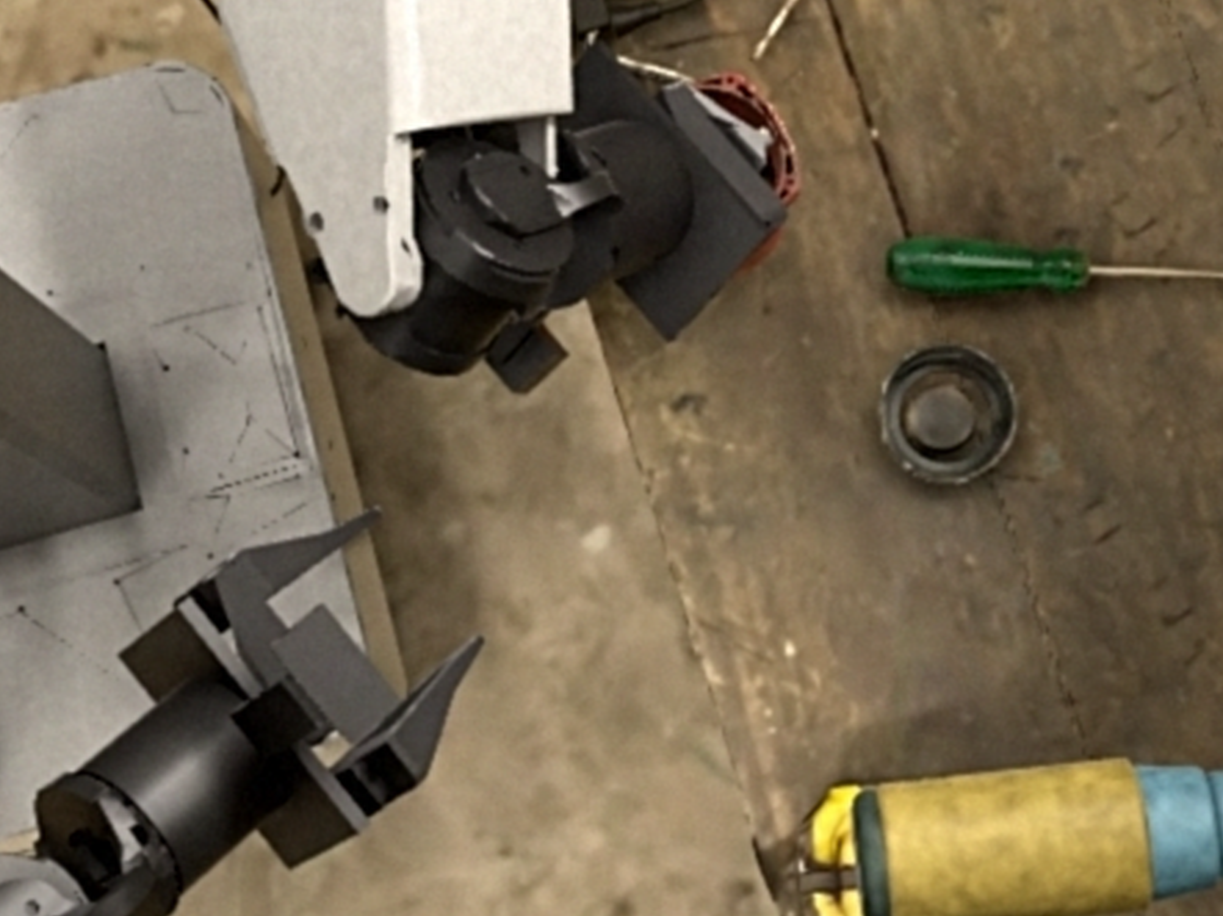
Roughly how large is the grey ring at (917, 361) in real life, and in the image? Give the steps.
Real span ~ 6.5 cm
Opposite edges: (947, 343), (947, 484)
Apparent span = 484 - 343 = 141 px
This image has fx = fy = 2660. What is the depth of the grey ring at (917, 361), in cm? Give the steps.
Distance = focal length * real span / apparent span = 2660 * 6.5 / 141 = 122.6 cm
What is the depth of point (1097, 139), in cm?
124.3
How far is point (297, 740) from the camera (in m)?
0.893
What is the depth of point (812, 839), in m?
1.135
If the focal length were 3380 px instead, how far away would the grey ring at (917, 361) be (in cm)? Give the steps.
Distance = focal length * real span / apparent span = 3380 * 6.5 / 141 = 155.8 cm
